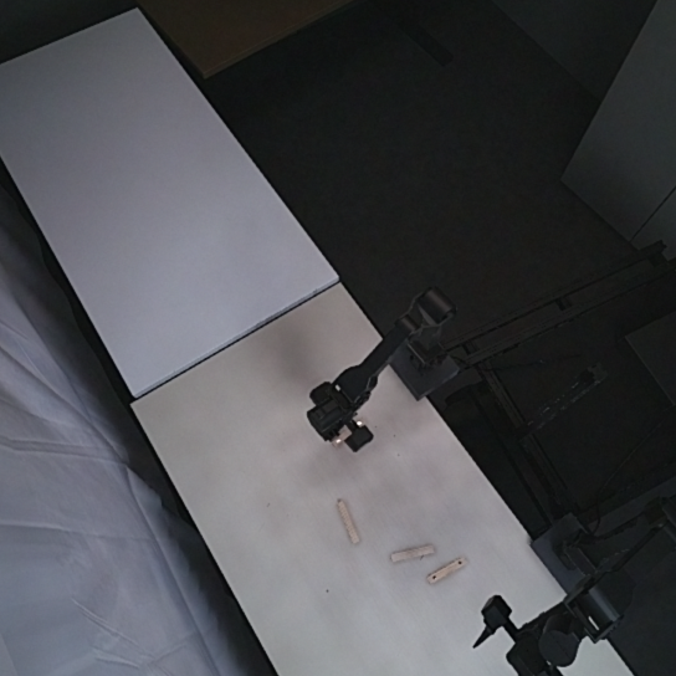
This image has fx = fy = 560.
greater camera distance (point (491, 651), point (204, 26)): point (204, 26)
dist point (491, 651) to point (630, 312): 1.05 metres
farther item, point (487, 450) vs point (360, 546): point (487, 450)
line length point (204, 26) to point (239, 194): 0.81 metres
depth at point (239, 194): 1.83 metres
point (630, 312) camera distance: 1.69 metres
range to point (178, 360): 1.61 metres
